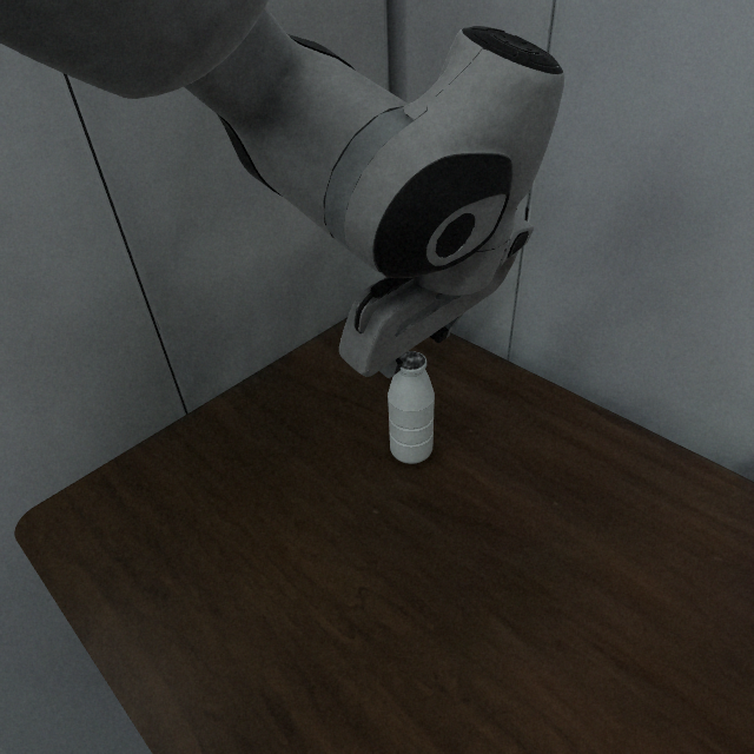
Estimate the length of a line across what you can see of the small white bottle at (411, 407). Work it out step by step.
Actual size ~ 4.8 cm
Edges: (388, 407), (433, 407)
Size in pixels = 433 - 388 = 45 px
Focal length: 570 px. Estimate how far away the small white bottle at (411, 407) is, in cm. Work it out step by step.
Distance = focal length * actual size / size in pixels = 570 * 4.8 / 45 = 60.8 cm
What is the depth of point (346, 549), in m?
0.59
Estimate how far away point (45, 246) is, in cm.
54.8
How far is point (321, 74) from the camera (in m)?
0.35
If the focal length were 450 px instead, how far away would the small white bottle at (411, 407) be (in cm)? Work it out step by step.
Distance = focal length * actual size / size in pixels = 450 * 4.8 / 45 = 48.0 cm
